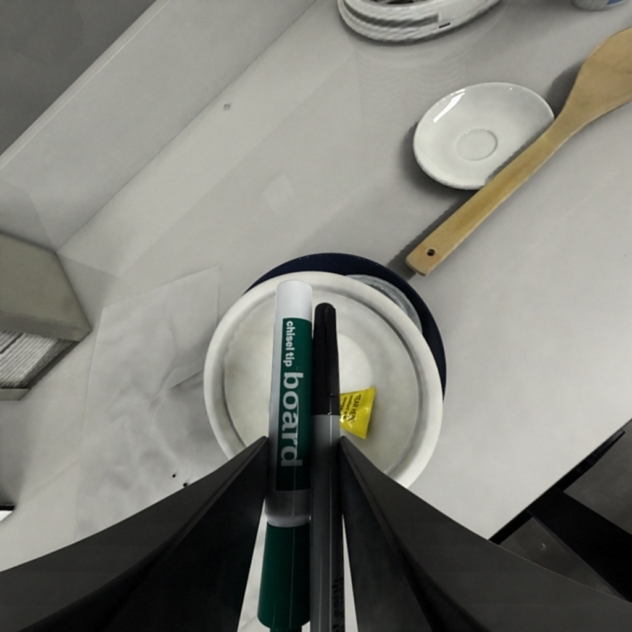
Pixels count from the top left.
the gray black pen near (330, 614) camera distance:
7.7 cm.
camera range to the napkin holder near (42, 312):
31.3 cm.
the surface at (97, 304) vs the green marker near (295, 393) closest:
The green marker near (295, 393).
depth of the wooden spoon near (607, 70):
23.6 cm.
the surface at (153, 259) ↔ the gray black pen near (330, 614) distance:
39.2 cm.
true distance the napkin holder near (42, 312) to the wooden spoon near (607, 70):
61.7 cm.
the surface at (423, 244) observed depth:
24.3 cm.
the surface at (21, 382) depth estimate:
35.6 cm.
